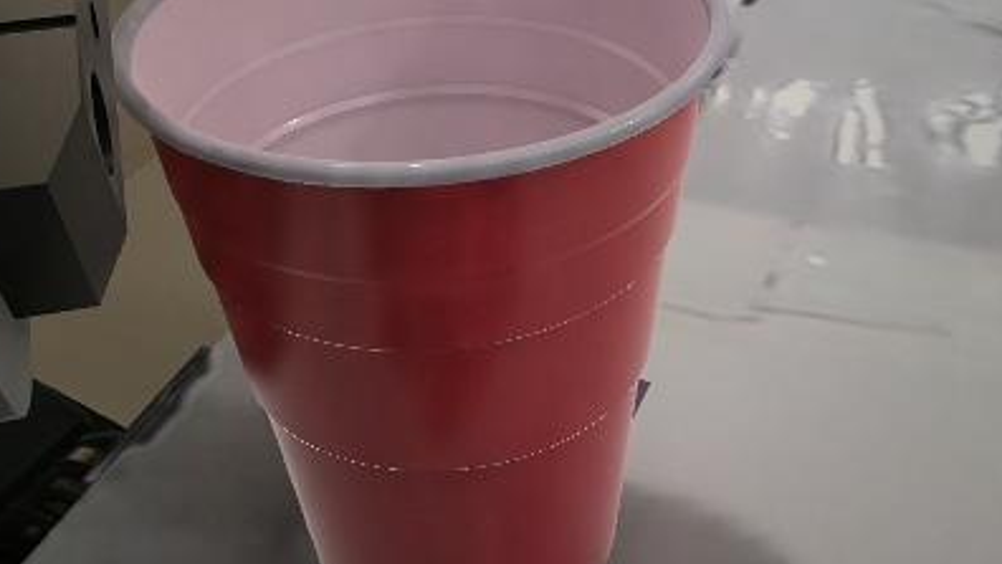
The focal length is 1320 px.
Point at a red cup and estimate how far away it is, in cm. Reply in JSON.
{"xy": [431, 185], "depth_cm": 16.5}
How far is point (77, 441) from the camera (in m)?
0.606
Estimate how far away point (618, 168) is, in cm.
17.7
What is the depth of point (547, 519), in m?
0.220
